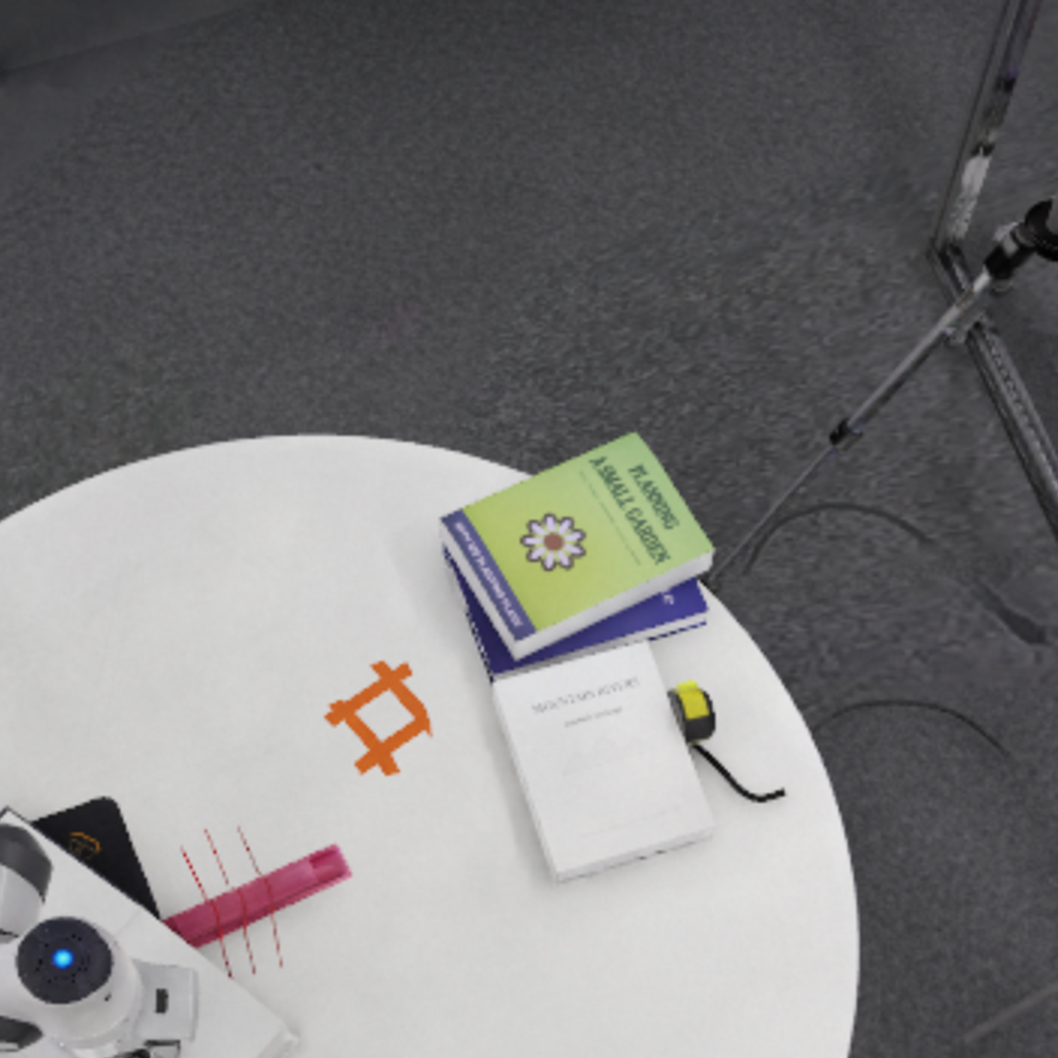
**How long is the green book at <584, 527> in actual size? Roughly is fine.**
About 0.3 m, I think.

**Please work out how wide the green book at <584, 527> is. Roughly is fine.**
About 0.2 m.

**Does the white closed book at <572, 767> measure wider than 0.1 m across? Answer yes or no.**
yes

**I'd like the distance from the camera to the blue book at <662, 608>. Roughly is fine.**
Estimated at 2.1 m.

